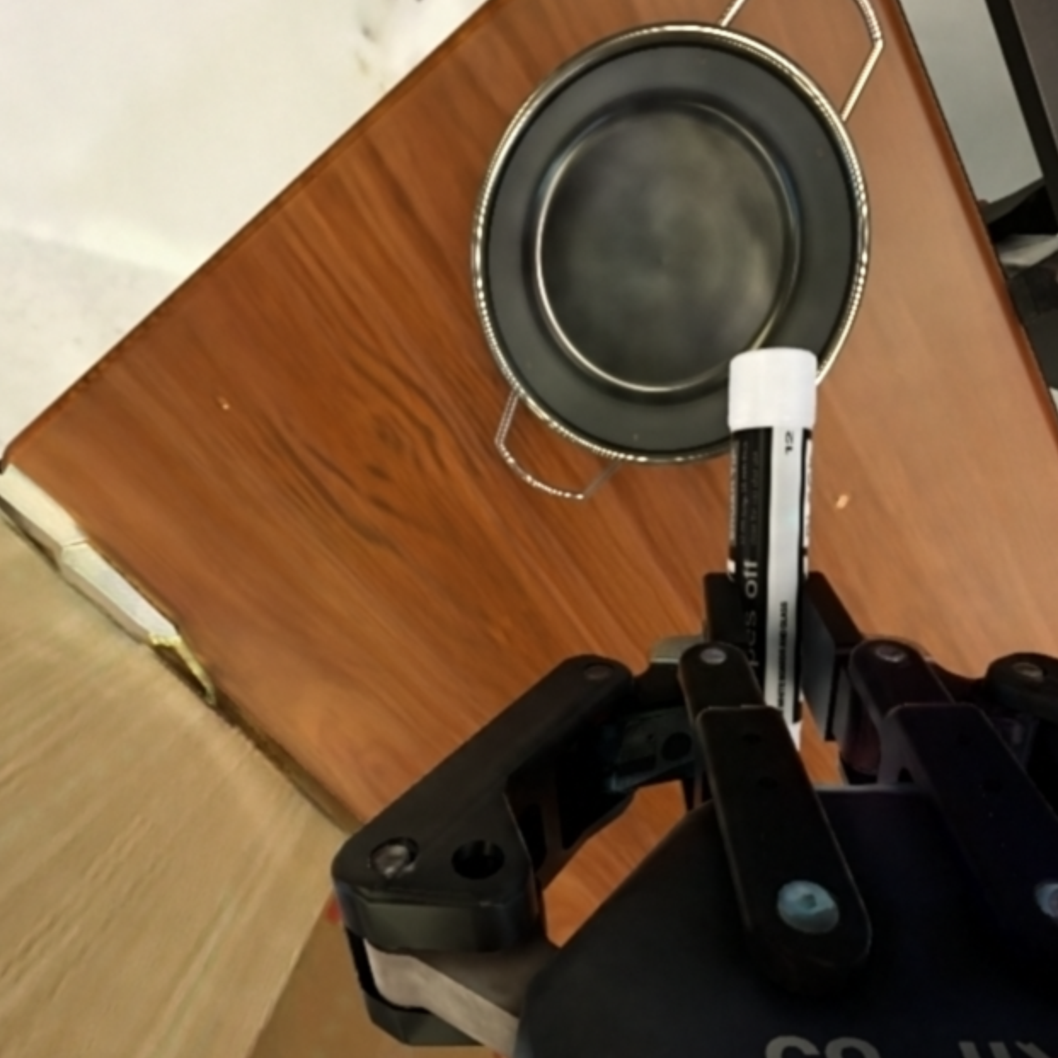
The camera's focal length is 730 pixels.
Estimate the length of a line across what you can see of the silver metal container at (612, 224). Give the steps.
True span ≈ 9.4 cm
Edges: (473, 215), (870, 243)
Apparent span = sqrt((870 - 473)^2 + (243 - 215)^2) = 398 px
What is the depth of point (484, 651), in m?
0.312
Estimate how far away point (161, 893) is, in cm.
27.5
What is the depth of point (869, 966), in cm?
7.3
